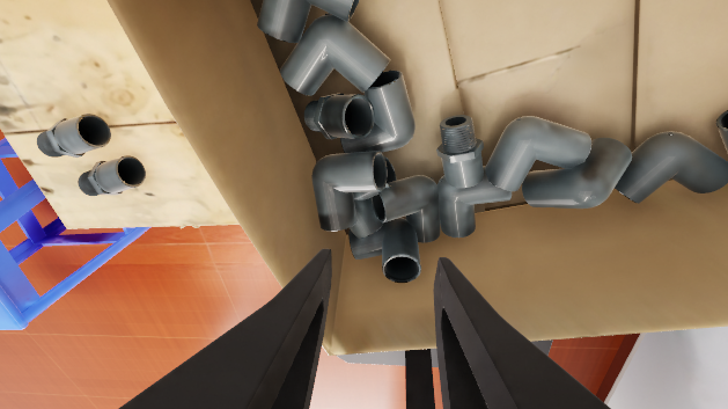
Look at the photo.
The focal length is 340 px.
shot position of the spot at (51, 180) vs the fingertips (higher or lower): Higher.
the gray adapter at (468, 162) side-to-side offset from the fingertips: Right 51 mm.
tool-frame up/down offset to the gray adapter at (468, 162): Down 18 mm.
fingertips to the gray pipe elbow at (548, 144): 146 mm.
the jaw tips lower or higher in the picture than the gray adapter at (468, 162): Lower.
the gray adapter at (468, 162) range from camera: 214 mm.
